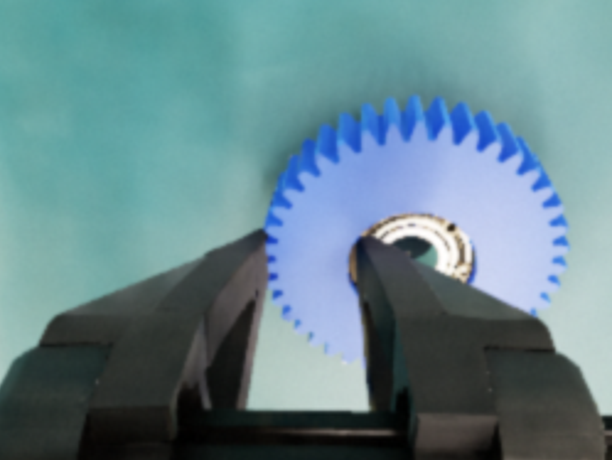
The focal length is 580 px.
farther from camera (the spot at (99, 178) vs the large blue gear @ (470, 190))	spot at (99, 178)
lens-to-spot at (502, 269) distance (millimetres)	155
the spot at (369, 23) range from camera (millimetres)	158
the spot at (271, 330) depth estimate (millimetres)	218
